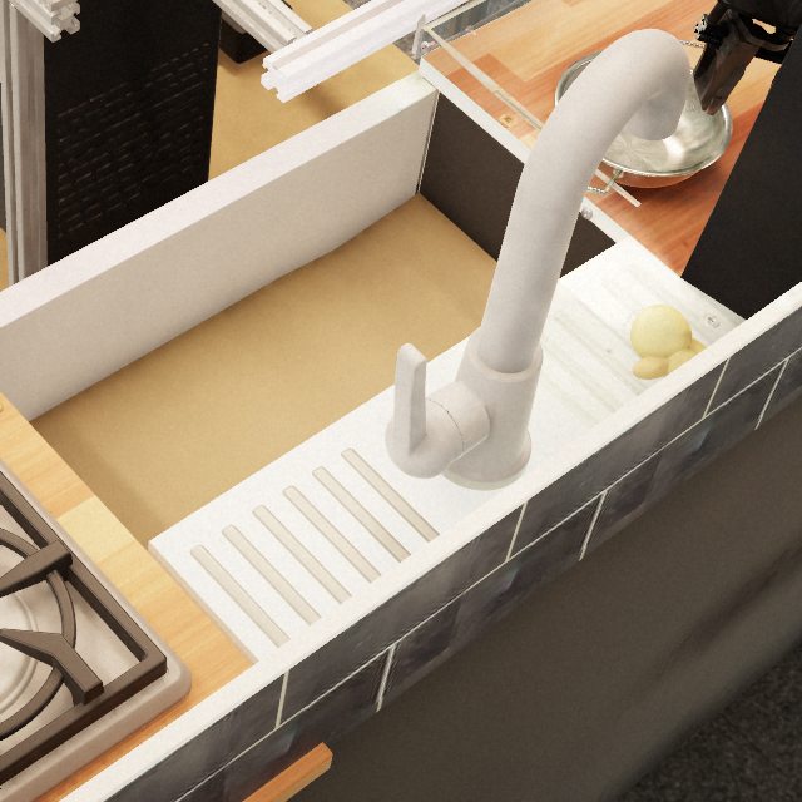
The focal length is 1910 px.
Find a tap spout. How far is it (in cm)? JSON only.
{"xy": [644, 78], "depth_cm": 74.3}
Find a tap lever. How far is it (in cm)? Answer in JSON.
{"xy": [420, 453], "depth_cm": 82.8}
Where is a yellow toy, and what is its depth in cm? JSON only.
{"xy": [663, 355], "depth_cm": 92.9}
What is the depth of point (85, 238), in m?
1.390
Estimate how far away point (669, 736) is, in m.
1.350
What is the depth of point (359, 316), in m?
1.068
